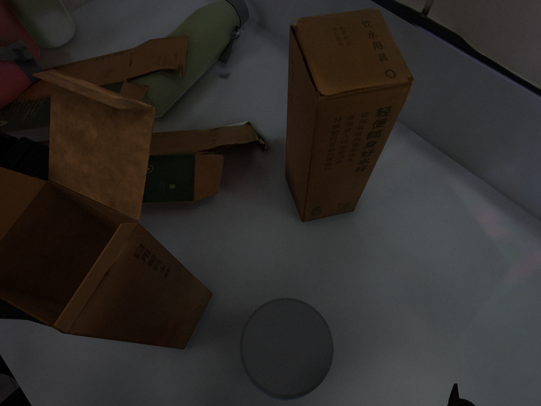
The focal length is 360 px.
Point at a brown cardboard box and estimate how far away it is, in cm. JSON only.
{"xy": [124, 296], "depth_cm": 19.9}
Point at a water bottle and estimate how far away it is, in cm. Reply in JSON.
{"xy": [285, 325], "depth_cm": 17.0}
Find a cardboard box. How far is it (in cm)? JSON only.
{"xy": [178, 177], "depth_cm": 39.0}
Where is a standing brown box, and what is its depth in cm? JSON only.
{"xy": [338, 117], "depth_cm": 23.6}
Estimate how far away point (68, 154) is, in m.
0.185
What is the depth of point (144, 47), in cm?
43.1
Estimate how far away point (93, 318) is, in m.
0.177
